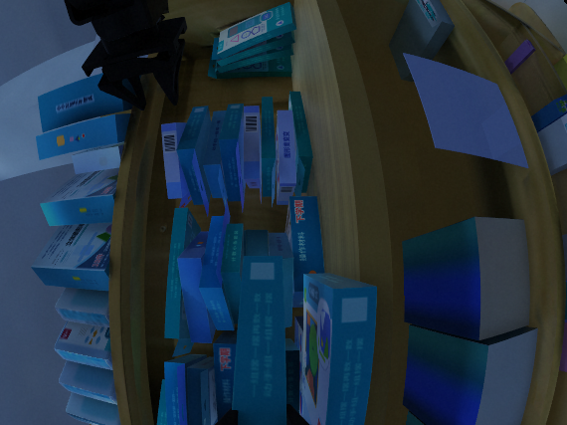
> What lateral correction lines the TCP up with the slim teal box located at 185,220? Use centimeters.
10.1 to the left
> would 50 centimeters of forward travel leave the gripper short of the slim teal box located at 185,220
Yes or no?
No.
